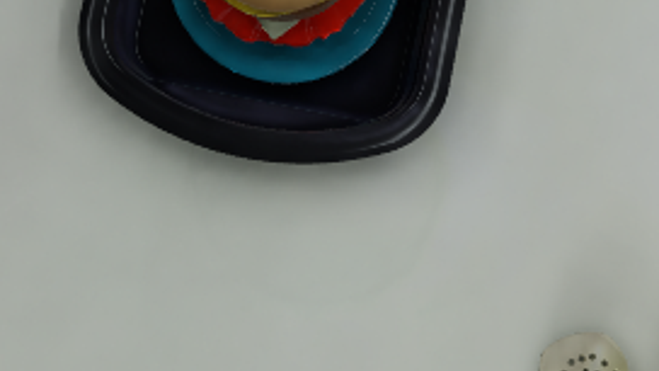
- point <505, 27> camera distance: 54.2cm
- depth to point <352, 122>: 51.7cm
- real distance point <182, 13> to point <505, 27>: 13.9cm
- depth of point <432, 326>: 53.1cm
